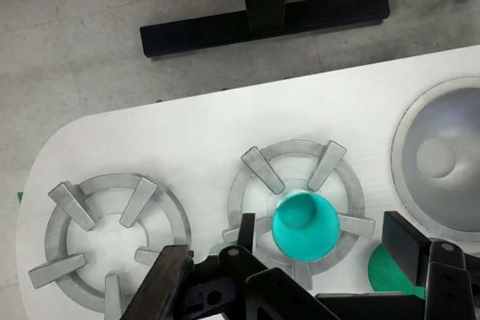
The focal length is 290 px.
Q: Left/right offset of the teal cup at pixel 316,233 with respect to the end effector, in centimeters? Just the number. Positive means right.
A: 1.3
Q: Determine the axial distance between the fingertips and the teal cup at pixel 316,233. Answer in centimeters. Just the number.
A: 6.4
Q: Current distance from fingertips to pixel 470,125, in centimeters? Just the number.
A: 27.1
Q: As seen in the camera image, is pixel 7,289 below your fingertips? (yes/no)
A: Yes
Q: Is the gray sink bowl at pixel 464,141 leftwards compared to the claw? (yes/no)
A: No
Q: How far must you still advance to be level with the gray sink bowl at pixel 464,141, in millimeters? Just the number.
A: 173
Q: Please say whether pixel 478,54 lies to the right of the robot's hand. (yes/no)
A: Yes
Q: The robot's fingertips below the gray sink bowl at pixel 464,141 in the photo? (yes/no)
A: Yes
